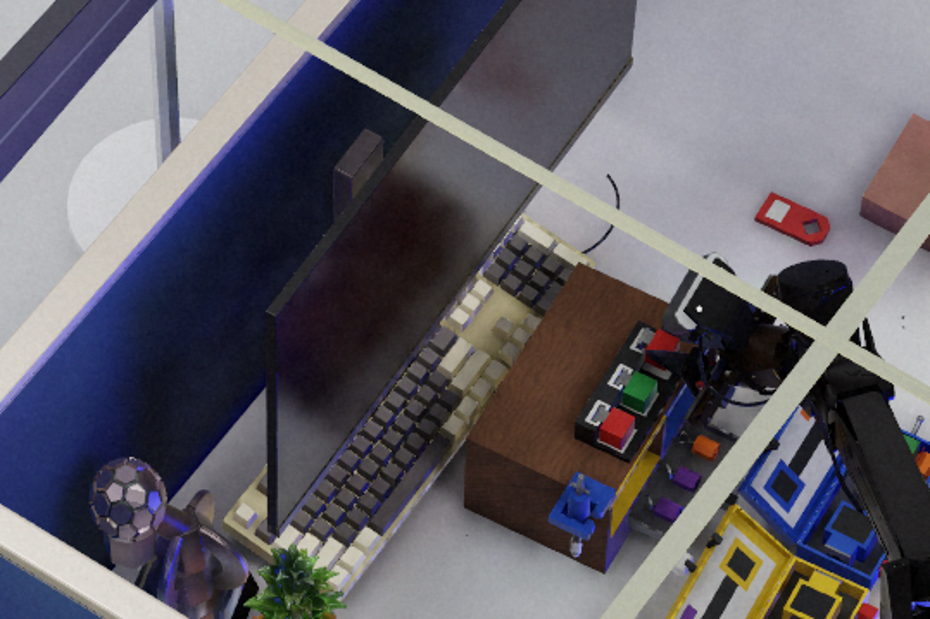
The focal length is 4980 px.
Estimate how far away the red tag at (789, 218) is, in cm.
477.2
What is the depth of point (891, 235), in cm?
473.7
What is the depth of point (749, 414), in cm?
462.8
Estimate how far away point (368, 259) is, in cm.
421.5
